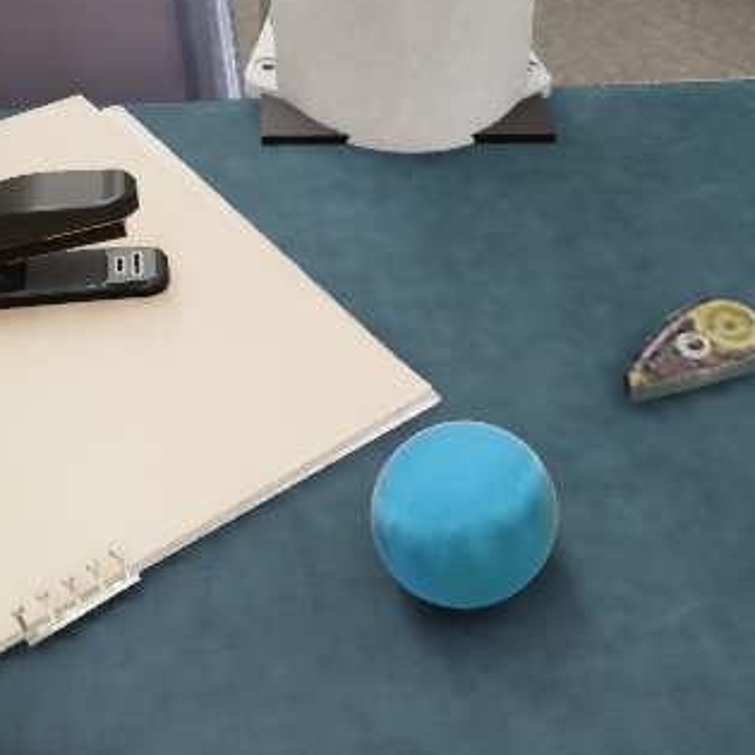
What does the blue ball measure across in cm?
6.5 cm

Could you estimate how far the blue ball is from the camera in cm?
32.0 cm

